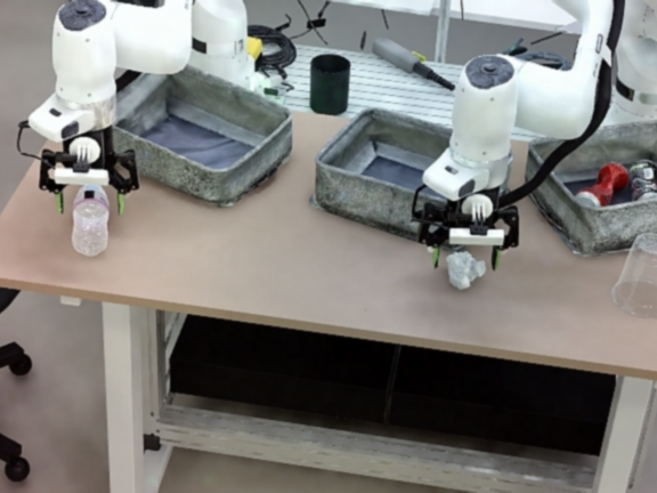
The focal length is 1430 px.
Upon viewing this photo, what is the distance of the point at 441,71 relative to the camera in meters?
3.058

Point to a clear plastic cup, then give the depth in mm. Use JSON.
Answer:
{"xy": [641, 285], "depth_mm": 2152}

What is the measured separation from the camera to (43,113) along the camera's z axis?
2.104m

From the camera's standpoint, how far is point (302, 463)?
3009 millimetres

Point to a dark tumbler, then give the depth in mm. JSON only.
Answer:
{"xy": [334, 70], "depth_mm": 2903}

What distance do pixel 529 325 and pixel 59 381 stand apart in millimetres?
1505

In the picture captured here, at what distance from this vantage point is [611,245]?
2.293 meters

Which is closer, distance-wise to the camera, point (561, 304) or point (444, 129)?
point (561, 304)

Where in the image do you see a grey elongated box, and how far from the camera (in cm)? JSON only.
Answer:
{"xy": [403, 63], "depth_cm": 303.2}

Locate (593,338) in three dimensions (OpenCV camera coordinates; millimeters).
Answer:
(395, 137, 2122)

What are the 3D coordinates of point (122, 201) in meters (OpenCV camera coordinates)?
(-0.321, -0.070, 2.238)

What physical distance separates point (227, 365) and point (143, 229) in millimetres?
754

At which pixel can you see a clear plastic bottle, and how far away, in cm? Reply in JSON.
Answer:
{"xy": [87, 213], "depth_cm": 221.6}

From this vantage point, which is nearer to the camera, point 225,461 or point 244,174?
point 244,174

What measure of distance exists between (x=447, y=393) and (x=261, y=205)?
2.553ft

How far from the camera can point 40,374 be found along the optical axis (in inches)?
131.05

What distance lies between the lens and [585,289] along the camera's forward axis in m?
2.220

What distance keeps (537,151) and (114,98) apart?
734 mm

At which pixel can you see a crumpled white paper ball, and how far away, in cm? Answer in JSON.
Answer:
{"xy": [456, 265], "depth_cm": 219.0}

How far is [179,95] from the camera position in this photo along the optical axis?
2562mm

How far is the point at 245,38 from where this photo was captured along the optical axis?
274.0 centimetres

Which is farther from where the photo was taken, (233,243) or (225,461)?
(225,461)
